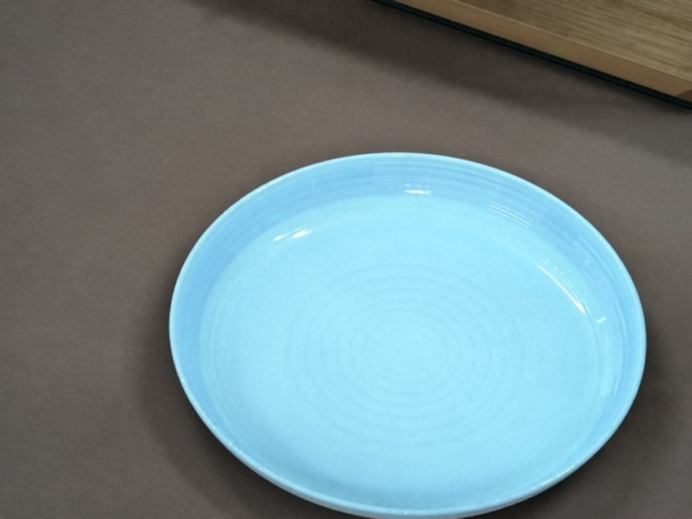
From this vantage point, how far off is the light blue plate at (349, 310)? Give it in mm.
963
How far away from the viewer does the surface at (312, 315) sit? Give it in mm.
960
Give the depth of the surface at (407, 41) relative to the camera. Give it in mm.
1078
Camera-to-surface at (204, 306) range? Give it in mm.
956
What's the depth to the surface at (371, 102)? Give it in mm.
1051
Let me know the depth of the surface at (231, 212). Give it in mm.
972
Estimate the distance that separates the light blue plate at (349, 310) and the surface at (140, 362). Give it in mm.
86
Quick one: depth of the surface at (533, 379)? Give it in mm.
942
